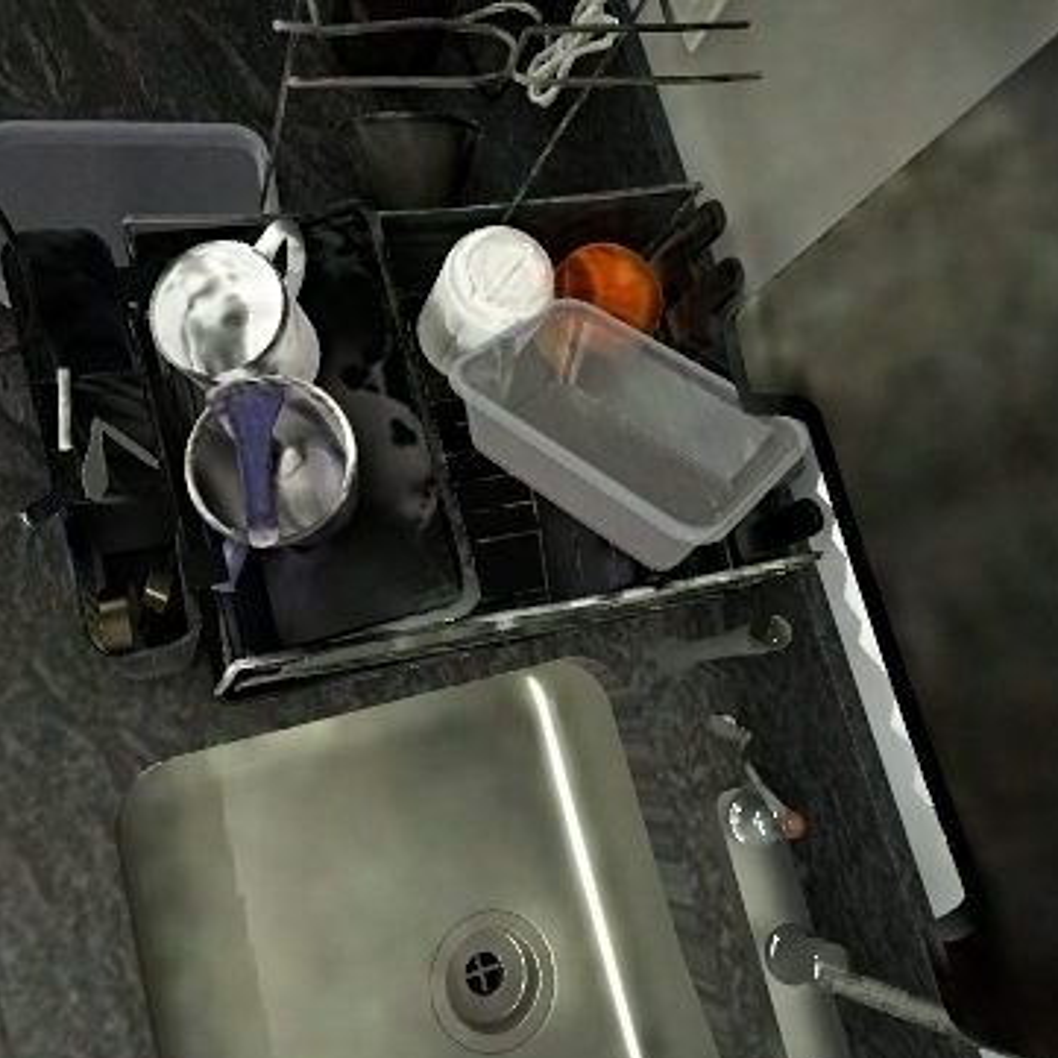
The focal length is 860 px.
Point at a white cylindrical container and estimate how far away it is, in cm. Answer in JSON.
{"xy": [523, 285], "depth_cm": 55.9}
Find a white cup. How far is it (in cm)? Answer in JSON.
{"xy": [221, 323], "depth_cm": 54.7}
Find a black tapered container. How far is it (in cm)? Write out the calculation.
Position in the image: (408, 159)
Edge pixels: (352, 161), (474, 161)
Span in pixels = 474 - 352 = 122 px
Real span ≈ 9.7 cm
Distance from the camera = focal length * real span / span in pixels = 860 * 9.7 / 122 = 68.4 cm
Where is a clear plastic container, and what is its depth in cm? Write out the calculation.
Position in the image: (701, 455)
Edge pixels: (492, 337), (746, 511)
Span in pixels = sqrt((746 - 492)^2 + (511 - 337)^2) = 308 px
Real span ≈ 18.9 cm
Distance from the camera = focal length * real span / span in pixels = 860 * 18.9 / 308 = 52.8 cm
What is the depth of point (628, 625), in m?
0.695
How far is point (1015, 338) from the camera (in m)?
0.257
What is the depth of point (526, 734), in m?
0.802
